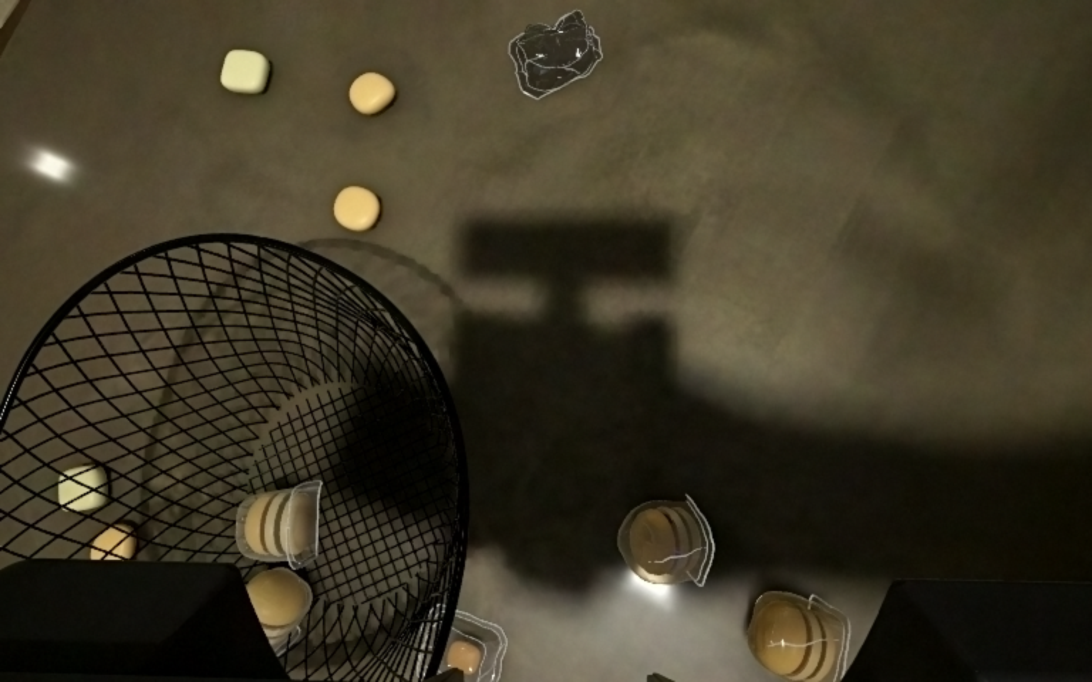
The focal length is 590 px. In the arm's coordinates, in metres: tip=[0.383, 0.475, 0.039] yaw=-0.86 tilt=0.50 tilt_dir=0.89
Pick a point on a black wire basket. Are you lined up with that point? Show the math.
Black wire basket: at (459, 458)
Spot straight below the gripper: (583, 563)
Offset right in the picture ≈ -0.032 m
Offset up in the picture ≈ 0.053 m
Picture right, in the arm's axes = (cos(yaw), sin(yaw)) = (cos(-0.86), sin(-0.86)) = (0.652, -0.758)
Picture up, in the arm's axes = (-sin(yaw), cos(yaw)) = (0.758, 0.652)
Move = offset right · picture right + offset up · picture up = -0.032 · (0.652, -0.758) + 0.053 · (0.758, 0.652) = (0.019, 0.059) m
Goal = tip + move = (0.383, 0.475) + (0.019, 0.059) = (0.402, 0.534) m
Length of the move = √(0.019² + 0.059²) = 0.062 m
Lined up (within 0.02 m)? 0.062 ≥ 0.02, so no
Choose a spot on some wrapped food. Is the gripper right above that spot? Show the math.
Wrapped food: at (292, 516)
Spot straight below the gripper: (583, 563)
Offset right in the picture ≈ -0.131 m
Offset up in the picture ≈ 0.021 m
Picture right, in the arm's axes = (cos(yaw), sin(yaw)) = (cos(-0.86), sin(-0.86)) = (0.652, -0.758)
Picture up, in the arm's axes = (-sin(yaw), cos(yaw)) = (0.758, 0.652)
Move = offset right · picture right + offset up · picture up = -0.131 · (0.652, -0.758) + 0.021 · (0.758, 0.652) = (-0.069, 0.113) m
Goal = tip + move = (0.383, 0.475) + (-0.069, 0.113) = (0.314, 0.588) m
Length of the move = √((-0.069)² + 0.113²) = 0.132 m
Lined up (within 0.02 m)? 0.132 ≥ 0.02, so no
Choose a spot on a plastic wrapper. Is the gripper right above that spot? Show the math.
Plastic wrapper: at (533, 50)
Spot straight below the gripper: (583, 563)
Offset right in the picture ≈ -0.026 m
Offset up in the picture ≈ 0.252 m
Picture right, in the arm's axes = (cos(yaw), sin(yaw)) = (cos(-0.86), sin(-0.86)) = (0.652, -0.758)
Picture up, in the arm's axes = (-sin(yaw), cos(yaw)) = (0.758, 0.652)
Move = offset right · picture right + offset up · picture up = -0.026 · (0.652, -0.758) + 0.252 · (0.758, 0.652) = (0.174, 0.184) m
Goal = tip + move = (0.383, 0.475) + (0.174, 0.184) = (0.557, 0.659) m
Length of the move = √(0.174² + 0.184²) = 0.253 m
Lined up (within 0.02 m)? 0.253 ≥ 0.02, so no
